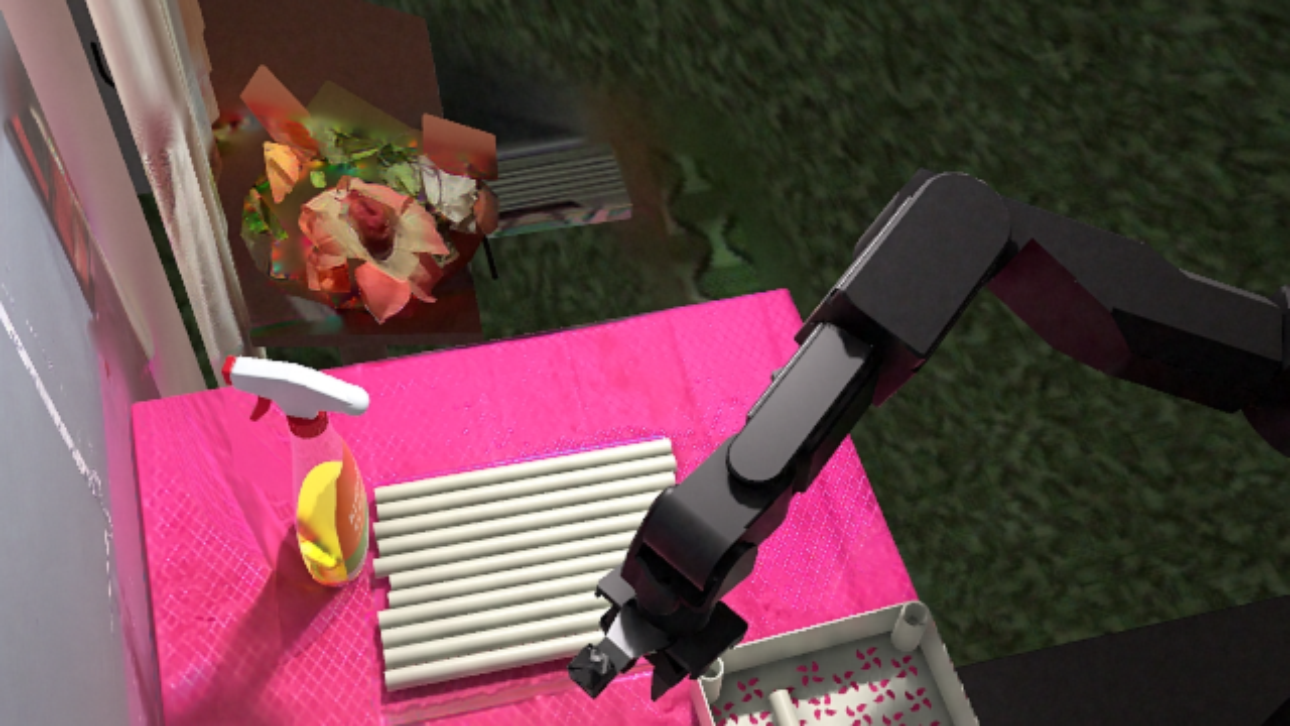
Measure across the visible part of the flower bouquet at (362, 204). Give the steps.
Real span ≈ 26.1 cm
Opposite edges: (262, 172), (479, 241)
Span in the image = √((479 − 262)² + (241 − 172)²) = 228 px
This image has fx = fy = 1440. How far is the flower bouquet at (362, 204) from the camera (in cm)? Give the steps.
Depth = focal length × real span ÷ span in the image = 1440 × 26.1 ÷ 228 = 164.8 cm
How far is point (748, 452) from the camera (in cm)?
100.5
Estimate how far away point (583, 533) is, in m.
1.32
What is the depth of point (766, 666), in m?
1.26
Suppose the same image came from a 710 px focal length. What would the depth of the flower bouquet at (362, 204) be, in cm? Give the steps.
Depth = focal length × real span ÷ span in the image = 710 × 26.1 ÷ 228 = 81.3 cm
